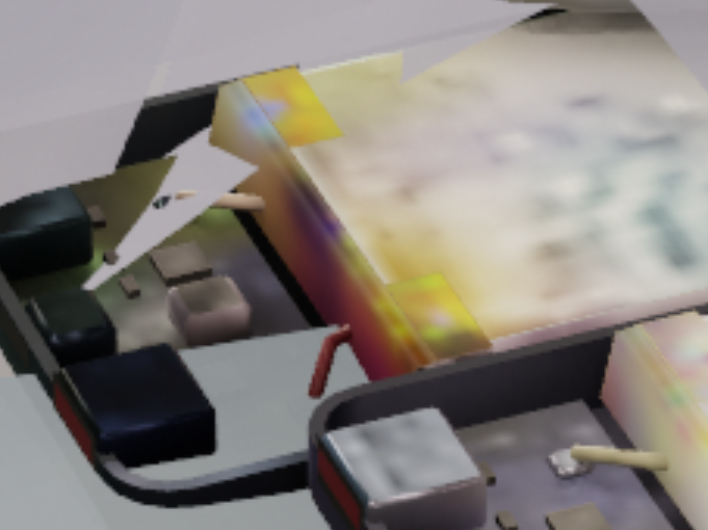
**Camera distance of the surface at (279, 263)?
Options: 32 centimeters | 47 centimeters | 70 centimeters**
70 centimeters

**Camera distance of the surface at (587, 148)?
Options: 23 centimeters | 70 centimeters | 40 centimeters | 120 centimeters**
70 centimeters

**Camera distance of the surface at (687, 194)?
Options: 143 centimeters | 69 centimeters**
69 centimeters

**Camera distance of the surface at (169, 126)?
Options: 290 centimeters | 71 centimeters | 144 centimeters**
71 centimeters

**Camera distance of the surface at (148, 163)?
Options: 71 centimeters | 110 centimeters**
71 centimeters

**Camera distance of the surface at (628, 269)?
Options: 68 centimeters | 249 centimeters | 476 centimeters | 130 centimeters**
68 centimeters

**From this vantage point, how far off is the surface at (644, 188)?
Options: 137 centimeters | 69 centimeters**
69 centimeters

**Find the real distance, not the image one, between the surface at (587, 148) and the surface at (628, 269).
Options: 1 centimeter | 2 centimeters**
2 centimeters

